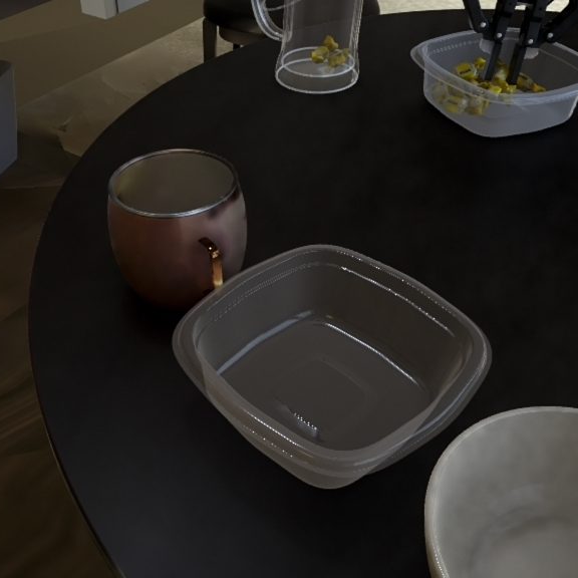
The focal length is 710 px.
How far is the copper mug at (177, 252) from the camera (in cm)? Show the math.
Real span ≈ 12.3 cm
Edge pixels: (177, 148), (177, 310)
Span in pixels = 310 - 148 = 162 px
Distance from the camera = focal length * real span / span in pixels = 710 * 12.3 / 162 = 53.9 cm
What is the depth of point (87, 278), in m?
0.582
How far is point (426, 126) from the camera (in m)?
0.769
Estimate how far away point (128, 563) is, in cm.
39.6
